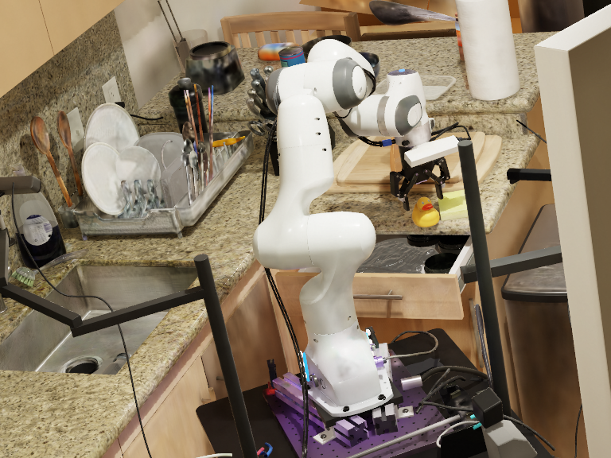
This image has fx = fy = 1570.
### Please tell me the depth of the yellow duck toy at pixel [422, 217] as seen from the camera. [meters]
The depth is 3.80m.

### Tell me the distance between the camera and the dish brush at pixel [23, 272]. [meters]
3.91m or so.

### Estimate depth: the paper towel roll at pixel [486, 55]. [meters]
I'd say 4.09m.

